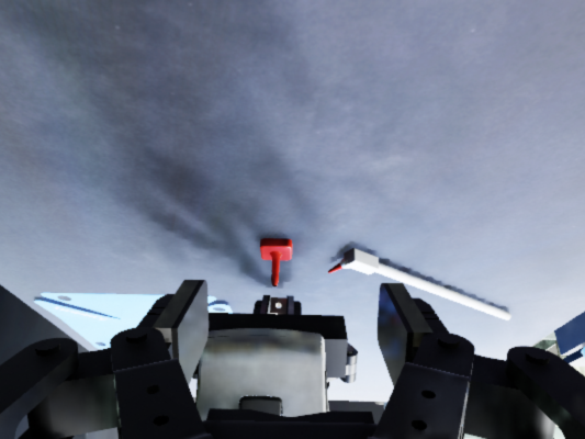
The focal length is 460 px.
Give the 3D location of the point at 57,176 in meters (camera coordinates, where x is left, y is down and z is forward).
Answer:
(0.156, -0.029, 0.308)

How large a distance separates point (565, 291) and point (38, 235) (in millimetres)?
478

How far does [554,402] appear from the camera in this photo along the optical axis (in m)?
0.09

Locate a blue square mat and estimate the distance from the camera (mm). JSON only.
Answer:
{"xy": [88, 328], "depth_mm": 580}

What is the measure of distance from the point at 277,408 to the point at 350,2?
19.0 cm

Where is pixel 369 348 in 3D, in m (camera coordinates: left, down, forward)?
(-0.103, 0.173, 0.624)

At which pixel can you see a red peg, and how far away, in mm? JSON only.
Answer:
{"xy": [272, 249], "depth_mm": 371}

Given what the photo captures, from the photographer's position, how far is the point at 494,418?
105 mm

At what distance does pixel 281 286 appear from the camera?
455 millimetres

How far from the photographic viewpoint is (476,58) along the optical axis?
21.9 cm

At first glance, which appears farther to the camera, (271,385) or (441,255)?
(441,255)

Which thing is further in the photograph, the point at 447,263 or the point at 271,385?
the point at 447,263

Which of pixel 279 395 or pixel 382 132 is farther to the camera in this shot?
pixel 382 132

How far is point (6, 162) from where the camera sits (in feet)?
0.97

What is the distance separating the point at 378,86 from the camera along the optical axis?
23.5cm

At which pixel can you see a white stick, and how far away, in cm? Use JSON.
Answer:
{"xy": [372, 263], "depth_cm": 38.6}

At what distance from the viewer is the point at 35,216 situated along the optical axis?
1.158 ft

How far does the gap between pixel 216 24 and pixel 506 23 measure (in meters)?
0.13

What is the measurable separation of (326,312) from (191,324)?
39.0 cm

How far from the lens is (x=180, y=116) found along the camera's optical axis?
0.26 meters
